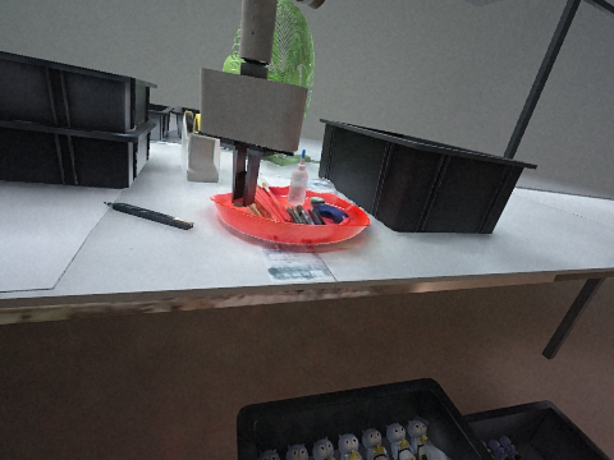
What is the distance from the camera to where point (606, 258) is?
61.4 centimetres

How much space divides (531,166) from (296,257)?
20.25 inches

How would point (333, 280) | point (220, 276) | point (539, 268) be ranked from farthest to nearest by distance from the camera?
point (539, 268)
point (333, 280)
point (220, 276)

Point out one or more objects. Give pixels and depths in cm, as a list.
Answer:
- white mat [47, 230]: 34.7 cm

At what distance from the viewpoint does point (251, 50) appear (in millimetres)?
365

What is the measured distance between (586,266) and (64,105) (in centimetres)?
94.3

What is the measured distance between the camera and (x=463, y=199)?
551 millimetres

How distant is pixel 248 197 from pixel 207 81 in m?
0.164

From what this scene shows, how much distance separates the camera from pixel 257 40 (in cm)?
36.1

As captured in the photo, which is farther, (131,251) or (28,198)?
(28,198)

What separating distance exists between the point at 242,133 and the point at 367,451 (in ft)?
1.588

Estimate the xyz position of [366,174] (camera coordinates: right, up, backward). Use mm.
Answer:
(131, 121, -621)

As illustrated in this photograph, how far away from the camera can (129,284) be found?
28.4cm

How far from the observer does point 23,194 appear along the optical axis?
16.66 inches

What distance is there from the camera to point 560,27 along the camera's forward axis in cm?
98.3

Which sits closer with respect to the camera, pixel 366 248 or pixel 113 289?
pixel 113 289

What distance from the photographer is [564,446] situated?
2.929 ft

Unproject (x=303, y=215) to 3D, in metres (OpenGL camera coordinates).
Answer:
(-0.004, 0.026, -0.503)
